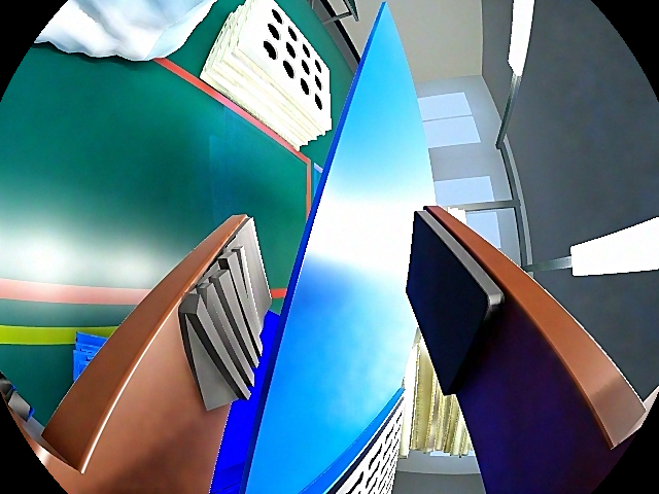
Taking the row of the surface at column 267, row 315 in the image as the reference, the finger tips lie above it.
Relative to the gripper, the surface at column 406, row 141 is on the right.
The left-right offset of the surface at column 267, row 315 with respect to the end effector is 1.5 inches left.
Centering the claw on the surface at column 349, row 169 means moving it 0.2 inches right and 0.7 inches up.
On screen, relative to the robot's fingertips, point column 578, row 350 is lower.
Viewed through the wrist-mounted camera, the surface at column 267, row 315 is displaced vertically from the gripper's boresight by 2.4 inches down.
